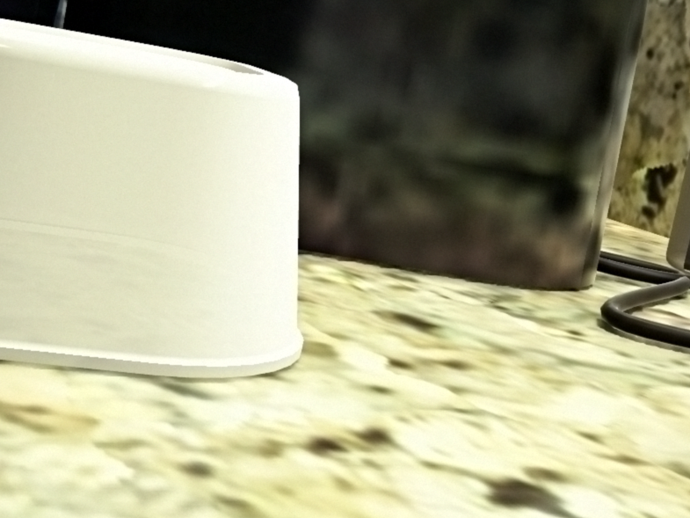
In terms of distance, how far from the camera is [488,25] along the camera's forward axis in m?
0.281

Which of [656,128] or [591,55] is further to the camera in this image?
[656,128]

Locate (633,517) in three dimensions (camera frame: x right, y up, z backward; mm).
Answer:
(36, -32, -148)

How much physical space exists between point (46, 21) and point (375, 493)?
0.171 m

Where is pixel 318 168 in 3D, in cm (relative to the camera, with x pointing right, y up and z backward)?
(-0.6, 2.2, -28.3)

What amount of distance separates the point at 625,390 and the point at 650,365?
0.087 feet

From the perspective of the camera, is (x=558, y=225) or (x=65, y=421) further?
(x=558, y=225)

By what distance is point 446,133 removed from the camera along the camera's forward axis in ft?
0.934

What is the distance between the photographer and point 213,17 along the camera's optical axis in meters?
0.273

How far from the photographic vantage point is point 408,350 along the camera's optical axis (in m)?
0.211

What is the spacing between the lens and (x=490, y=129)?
0.286 meters

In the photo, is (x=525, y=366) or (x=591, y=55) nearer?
(x=525, y=366)

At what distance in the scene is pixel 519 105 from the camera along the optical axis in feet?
0.937

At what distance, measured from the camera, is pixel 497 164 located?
0.944ft

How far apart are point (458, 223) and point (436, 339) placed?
71 millimetres

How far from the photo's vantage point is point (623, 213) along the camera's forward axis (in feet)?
1.634
